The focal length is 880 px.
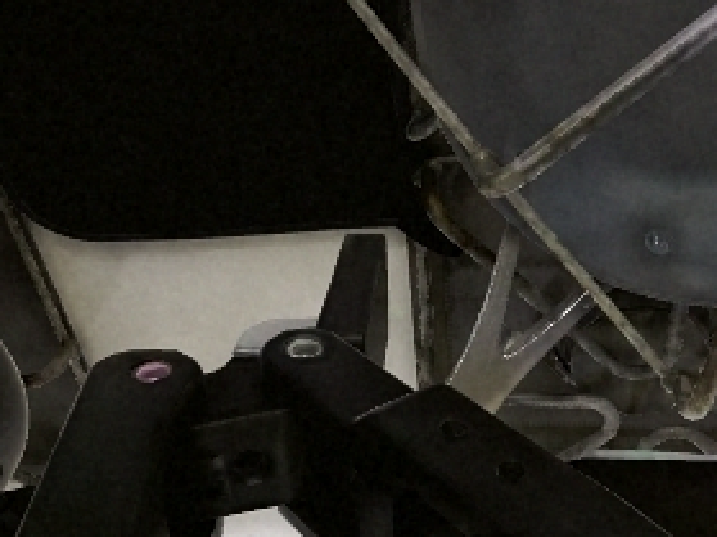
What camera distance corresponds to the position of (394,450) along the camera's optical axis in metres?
0.092

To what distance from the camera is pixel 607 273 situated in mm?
285

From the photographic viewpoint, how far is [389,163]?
14.20 inches

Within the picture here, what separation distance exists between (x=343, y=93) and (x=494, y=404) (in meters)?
0.133

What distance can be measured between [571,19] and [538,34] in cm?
1.1

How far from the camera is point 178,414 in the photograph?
107 millimetres

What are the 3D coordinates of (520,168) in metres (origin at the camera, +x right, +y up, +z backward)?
(0.042, 0.025, -0.224)

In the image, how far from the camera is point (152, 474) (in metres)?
0.096

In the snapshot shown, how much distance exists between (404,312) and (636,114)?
0.158 m

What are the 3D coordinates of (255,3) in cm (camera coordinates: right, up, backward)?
(-3.4, 9.3, -33.1)

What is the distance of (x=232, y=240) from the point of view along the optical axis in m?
0.405

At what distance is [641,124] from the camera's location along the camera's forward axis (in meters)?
0.299

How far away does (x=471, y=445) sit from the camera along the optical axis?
8.9 centimetres

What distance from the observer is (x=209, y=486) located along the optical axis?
0.119 meters

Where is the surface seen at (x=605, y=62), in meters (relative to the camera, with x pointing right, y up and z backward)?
(0.082, 0.067, -0.288)
